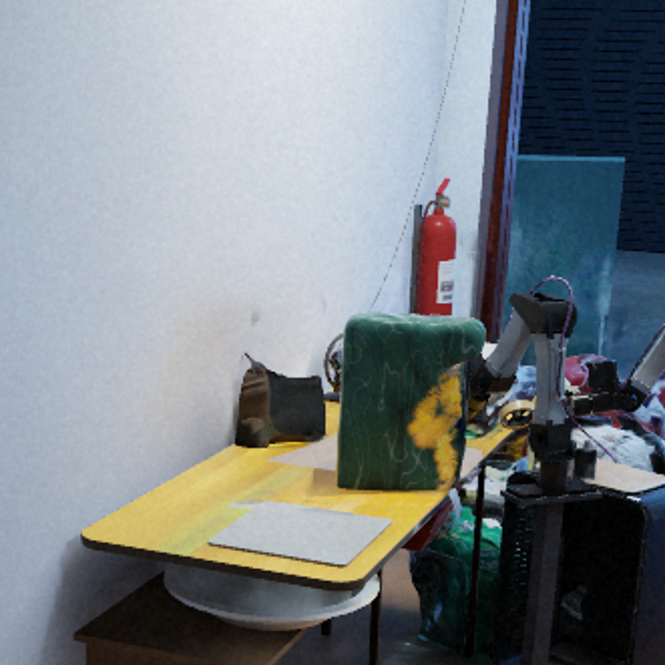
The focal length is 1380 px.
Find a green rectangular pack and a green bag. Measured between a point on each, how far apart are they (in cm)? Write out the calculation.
Green rectangular pack: at (386, 368), depth ≈ 287.7 cm
Green bag: at (430, 571), depth ≈ 393.4 cm
Difference across the image ≈ 53.6 cm
Depth difference = 393.4 - 287.7 = 105.7 cm
Straight-line distance = √(difference across the image² + depth difference²) = √(53.6² + 105.7²) = 118.5 cm
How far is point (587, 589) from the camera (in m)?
3.96
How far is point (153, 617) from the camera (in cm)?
277.2
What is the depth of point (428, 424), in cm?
292.8
